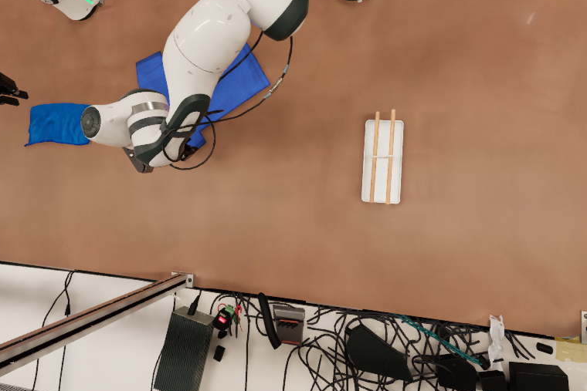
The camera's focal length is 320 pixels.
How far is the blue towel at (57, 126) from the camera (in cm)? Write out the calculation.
True span ≈ 15.4 cm
Opposite edges: (57, 103), (57, 143)
Span in pixels = 143 - 103 = 40 px
Depth = focal length · true span / span in pixels = 320 · 15.4 / 40 = 123.2 cm
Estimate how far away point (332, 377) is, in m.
0.938
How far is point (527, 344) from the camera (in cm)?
84.1
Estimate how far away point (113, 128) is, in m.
0.705
